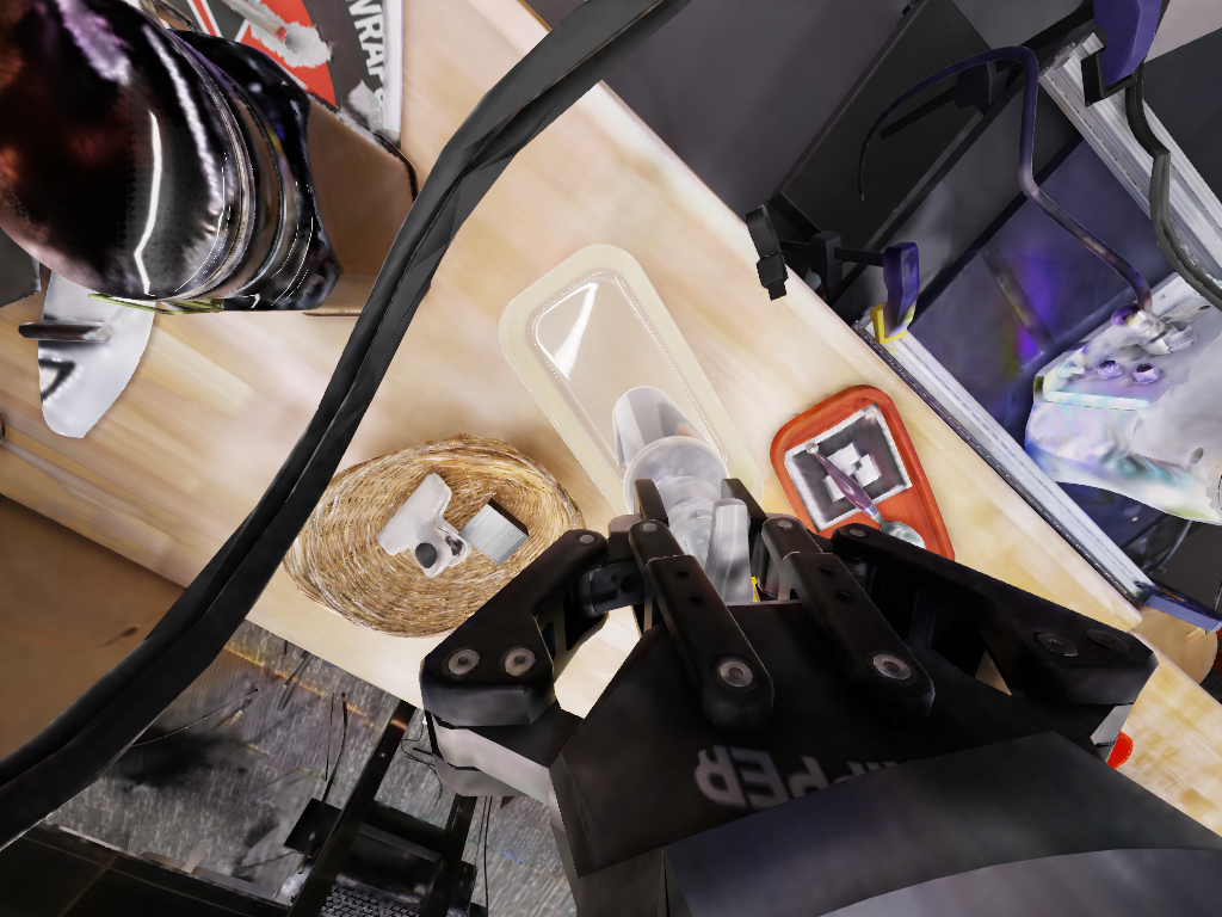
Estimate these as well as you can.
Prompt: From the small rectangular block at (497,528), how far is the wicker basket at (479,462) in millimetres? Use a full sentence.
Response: Going straight from the small rectangular block at (497,528) to the wicker basket at (479,462) covers 68 mm.

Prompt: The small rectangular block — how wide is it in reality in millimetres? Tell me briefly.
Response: Width-wise, the small rectangular block comes in at 48 mm.

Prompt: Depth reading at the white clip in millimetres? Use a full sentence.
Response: The distance from the camera to the white clip is 360 mm.

